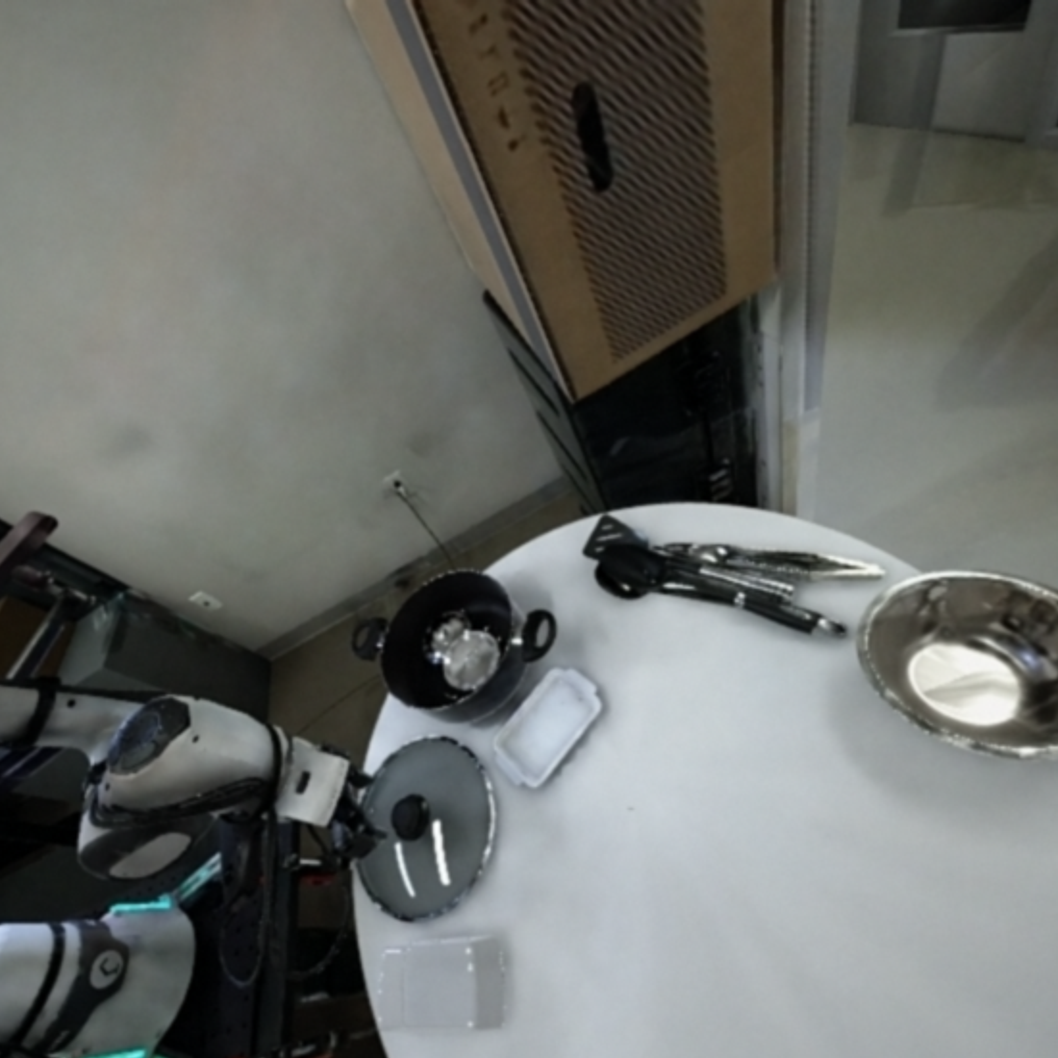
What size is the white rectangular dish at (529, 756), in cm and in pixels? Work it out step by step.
Actual size ≈ 18.1 cm
Edge pixels: (507, 775), (585, 677)
Apparent size = √((585 - 507)² + (775 - 677)²) = 125 px
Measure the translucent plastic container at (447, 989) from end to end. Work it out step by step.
Actual size ≈ 15.1 cm
Edge pixels: (379, 983), (503, 983)
Apparent size = 503 - 379 = 124 px
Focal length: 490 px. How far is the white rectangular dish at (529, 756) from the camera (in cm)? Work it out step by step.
Distance = focal length · actual size / apparent size = 490 · 18.1 / 125 = 71.0 cm
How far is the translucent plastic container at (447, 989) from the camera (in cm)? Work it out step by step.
Distance = focal length · actual size / apparent size = 490 · 15.1 / 124 = 59.7 cm
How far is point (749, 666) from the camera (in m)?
0.653
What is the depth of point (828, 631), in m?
0.616
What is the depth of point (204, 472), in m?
1.551
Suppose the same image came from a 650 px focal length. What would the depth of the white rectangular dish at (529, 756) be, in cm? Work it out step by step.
Distance = focal length · actual size / apparent size = 650 · 18.1 / 125 = 94.1 cm
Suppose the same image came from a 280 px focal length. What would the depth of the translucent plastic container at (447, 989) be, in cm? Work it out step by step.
Distance = focal length · actual size / apparent size = 280 · 15.1 / 124 = 34.1 cm
